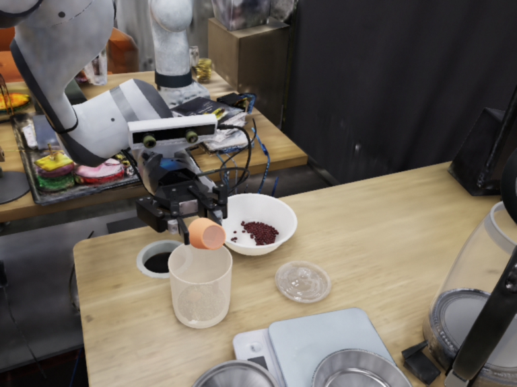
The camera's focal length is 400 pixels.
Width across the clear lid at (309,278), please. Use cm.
The clear lid at (309,278): about 9.0 cm.
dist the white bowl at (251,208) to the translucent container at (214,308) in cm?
The distance is about 26.6 cm.
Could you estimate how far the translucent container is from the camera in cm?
Roughly 56.1 cm.
